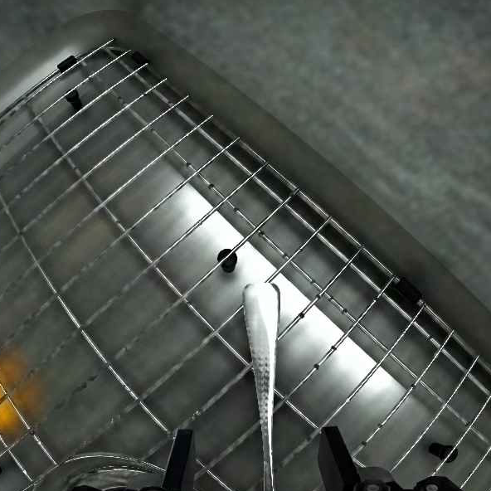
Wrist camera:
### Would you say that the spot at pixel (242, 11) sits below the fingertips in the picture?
No.

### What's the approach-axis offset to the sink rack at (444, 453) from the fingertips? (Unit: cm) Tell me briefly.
2.2 cm more.

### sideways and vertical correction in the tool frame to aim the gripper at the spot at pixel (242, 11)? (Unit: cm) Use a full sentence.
Move the gripper 0.6 cm to the left and 20.5 cm up.

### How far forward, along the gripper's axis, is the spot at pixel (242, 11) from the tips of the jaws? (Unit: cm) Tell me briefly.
4.6 cm along the approach axis.

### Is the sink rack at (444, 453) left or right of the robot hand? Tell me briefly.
Right, no doubt.

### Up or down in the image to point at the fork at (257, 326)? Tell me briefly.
Shift up, then it points at the fork at (257, 326).

